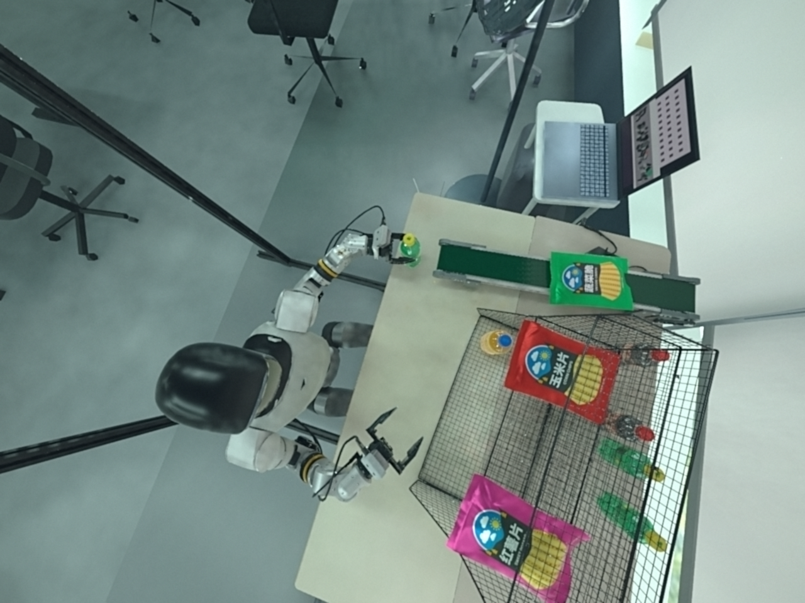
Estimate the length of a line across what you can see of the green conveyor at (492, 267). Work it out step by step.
Physical size ≈ 10.4 cm
Edge pixels: (490, 284), (496, 249)
Size in pixels = √((496 - 490)² + (284 - 249)²) = 36 px
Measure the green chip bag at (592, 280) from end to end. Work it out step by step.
Physical size ≈ 19.9 cm
Edge pixels: (551, 277), (625, 283)
Size in pixels = √((625 - 551)² + (283 - 277)²) = 74 px
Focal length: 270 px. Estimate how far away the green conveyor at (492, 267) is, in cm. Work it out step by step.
Depth = focal length · physical size / size in pixels = 270 · 10.4 / 36 = 78.0 cm
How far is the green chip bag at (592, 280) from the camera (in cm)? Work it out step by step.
Depth = focal length · physical size / size in pixels = 270 · 19.9 / 74 = 72.6 cm
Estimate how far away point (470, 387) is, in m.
0.779
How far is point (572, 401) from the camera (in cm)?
53.8
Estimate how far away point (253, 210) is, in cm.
184.7
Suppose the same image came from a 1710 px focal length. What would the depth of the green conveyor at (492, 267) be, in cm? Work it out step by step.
Depth = focal length · physical size / size in pixels = 1710 · 10.4 / 36 = 494.0 cm
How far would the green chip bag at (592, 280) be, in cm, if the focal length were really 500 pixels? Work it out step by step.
Depth = focal length · physical size / size in pixels = 500 · 19.9 / 74 = 134.5 cm
